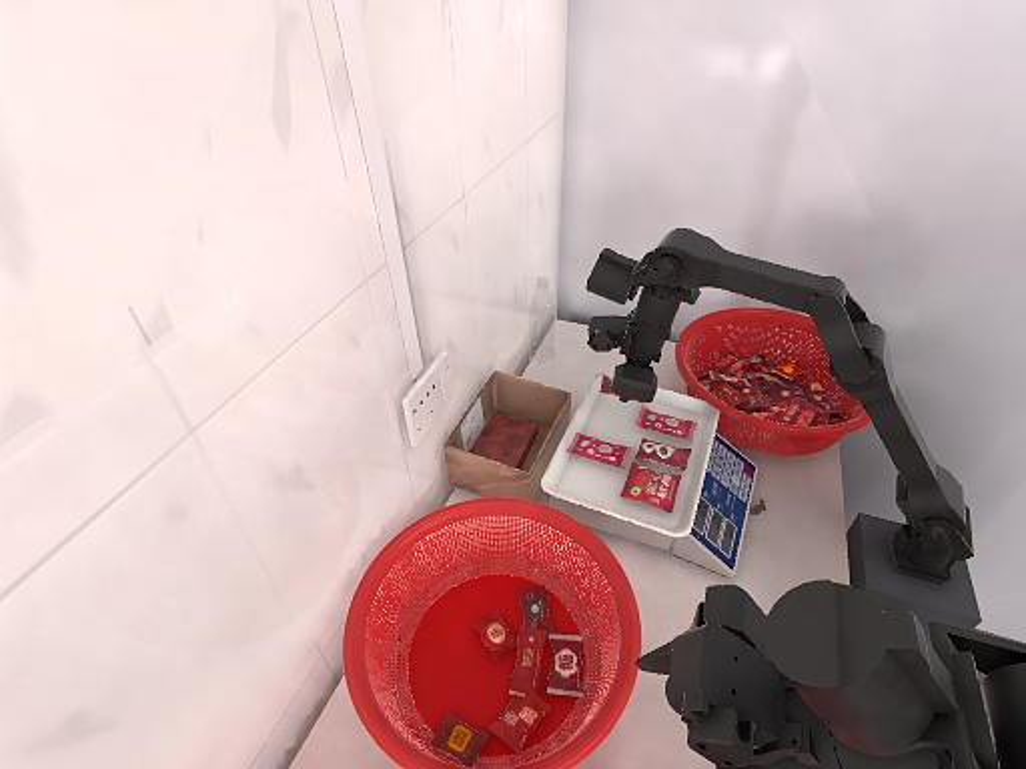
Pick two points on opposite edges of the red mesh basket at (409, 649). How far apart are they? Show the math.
Real span ~ 34.2 cm
Opposite edges: (343, 632), (640, 632)
Apparent span = 640 - 343 = 297 px
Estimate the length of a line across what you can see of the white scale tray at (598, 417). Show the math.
Real span ~ 22.4 cm
Opposite edges: (567, 428), (704, 474)
Apparent span = sqrt((704 - 567)**2 + (474 - 428)**2) = 145 px
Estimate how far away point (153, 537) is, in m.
0.417
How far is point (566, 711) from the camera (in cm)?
66.5
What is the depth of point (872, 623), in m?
0.258
